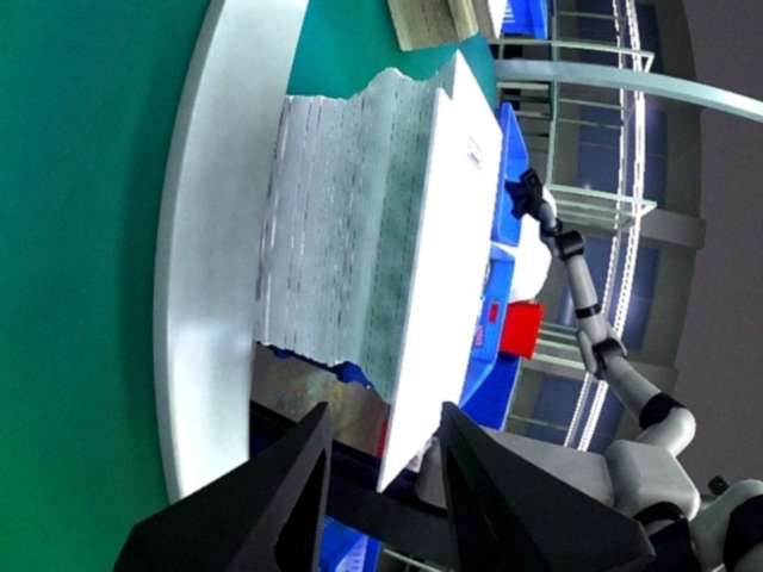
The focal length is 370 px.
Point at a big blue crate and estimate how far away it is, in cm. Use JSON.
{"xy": [502, 286], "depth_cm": 133.1}
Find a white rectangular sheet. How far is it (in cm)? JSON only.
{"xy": [461, 235], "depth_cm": 15.9}
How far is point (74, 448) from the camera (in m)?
0.115
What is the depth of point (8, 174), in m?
0.079
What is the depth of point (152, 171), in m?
0.137
